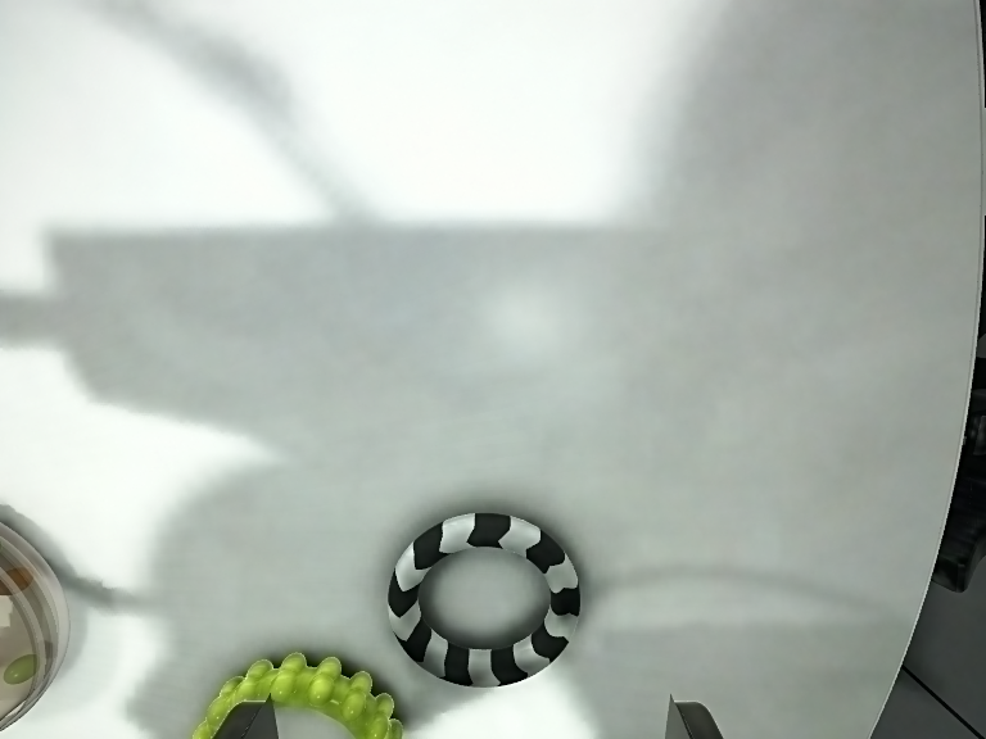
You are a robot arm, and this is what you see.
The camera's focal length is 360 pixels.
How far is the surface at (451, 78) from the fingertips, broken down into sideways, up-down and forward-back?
Approximately 0.5 cm left, 14.7 cm up and 2.9 cm forward.

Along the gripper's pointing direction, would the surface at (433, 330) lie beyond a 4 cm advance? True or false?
False

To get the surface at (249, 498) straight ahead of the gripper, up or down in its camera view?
Head up to aim at the surface at (249, 498).

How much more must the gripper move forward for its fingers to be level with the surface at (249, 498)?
Approx. 2.7 cm.

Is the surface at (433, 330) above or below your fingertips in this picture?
In the picture, the surface at (433, 330) is above the fingertips.

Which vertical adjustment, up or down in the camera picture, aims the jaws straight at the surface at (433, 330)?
In the picture, up.

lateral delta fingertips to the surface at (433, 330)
Looks like 1.2 cm left.

